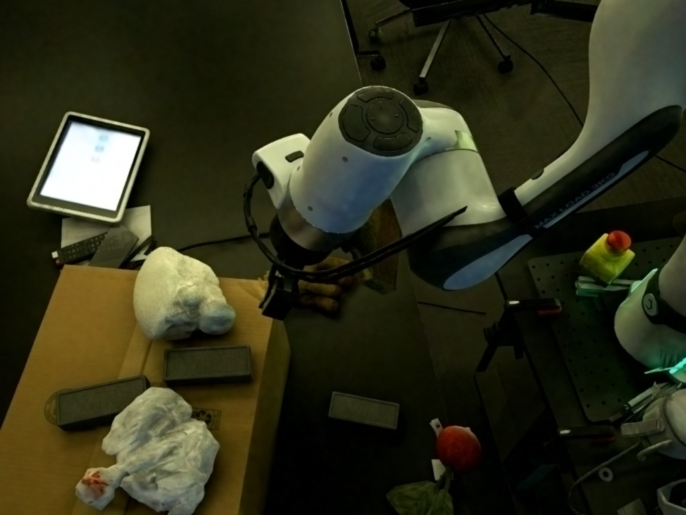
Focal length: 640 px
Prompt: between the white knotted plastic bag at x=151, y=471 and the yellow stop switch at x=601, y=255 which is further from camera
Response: I'd go with the yellow stop switch.

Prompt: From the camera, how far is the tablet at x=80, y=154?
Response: I'd estimate 1438 millimetres.

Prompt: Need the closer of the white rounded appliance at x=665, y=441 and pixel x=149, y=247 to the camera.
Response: The closer one is the white rounded appliance at x=665, y=441.

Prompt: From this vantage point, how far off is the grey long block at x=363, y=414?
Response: 1155 millimetres or so.

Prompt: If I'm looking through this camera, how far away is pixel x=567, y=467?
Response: Its depth is about 1105 millimetres.

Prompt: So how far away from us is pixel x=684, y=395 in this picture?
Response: Pixel x=684, y=395 sits about 813 millimetres away.

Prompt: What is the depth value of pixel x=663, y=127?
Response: Roughly 493 millimetres from the viewpoint.

